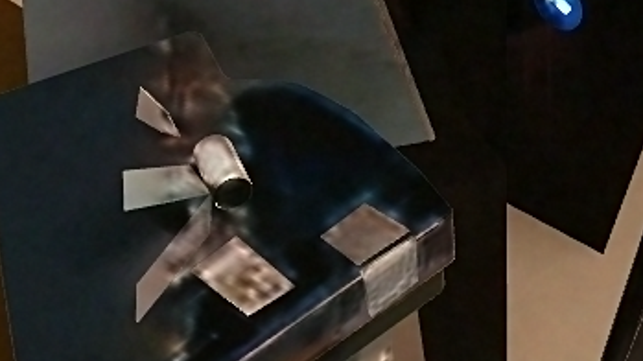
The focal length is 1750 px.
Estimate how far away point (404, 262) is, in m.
1.053
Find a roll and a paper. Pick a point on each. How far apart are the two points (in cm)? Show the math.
Roll: at (220, 181), depth: about 106.7 cm
Paper: at (164, 186), depth: about 110.3 cm
Gap in the image plane: about 3.6 cm
Depth gap = 110.3 - 106.7 = 3.6 cm
Straight-line distance = sqrt(gap in the image plane^2 + depth gap^2) = sqrt(3.6^2 + 3.6^2) = 5.1 cm
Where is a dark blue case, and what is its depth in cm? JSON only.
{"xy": [314, 227], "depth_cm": 106.6}
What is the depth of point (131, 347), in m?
1.017
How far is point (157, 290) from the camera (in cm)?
104.3
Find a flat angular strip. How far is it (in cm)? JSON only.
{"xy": [198, 231], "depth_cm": 107.3}
